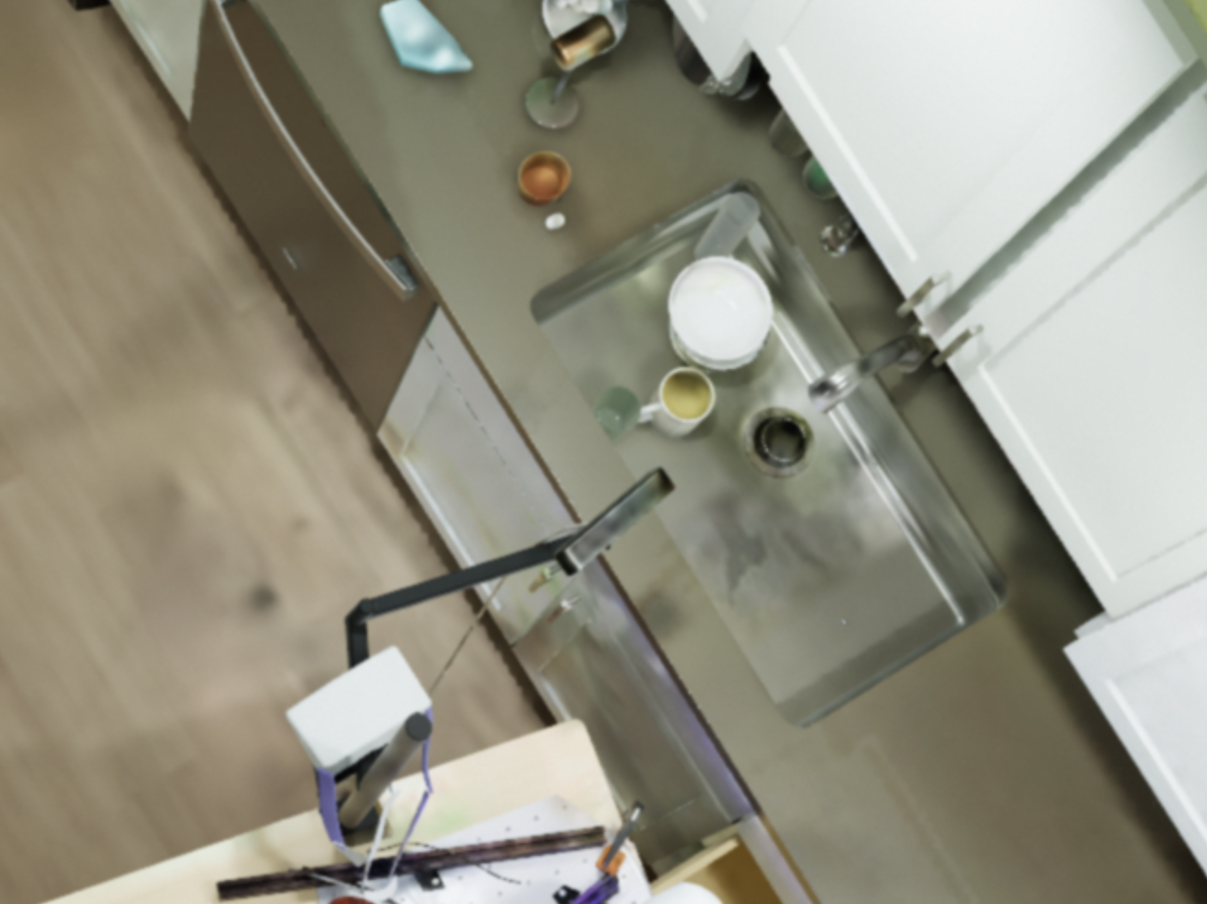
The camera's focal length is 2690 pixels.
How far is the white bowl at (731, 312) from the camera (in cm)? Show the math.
True span: about 15.1 cm
Opposite edges: (673, 285), (767, 332)
Span in pixels = sqrt((767 - 673)^2 + (332 - 285)^2) = 105 px
Depth = focal length * true span / span in pixels = 2690 * 15.1 / 105 = 386.8 cm
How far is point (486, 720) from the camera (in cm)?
456.1
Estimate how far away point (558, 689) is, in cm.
438.4
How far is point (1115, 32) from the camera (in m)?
2.53
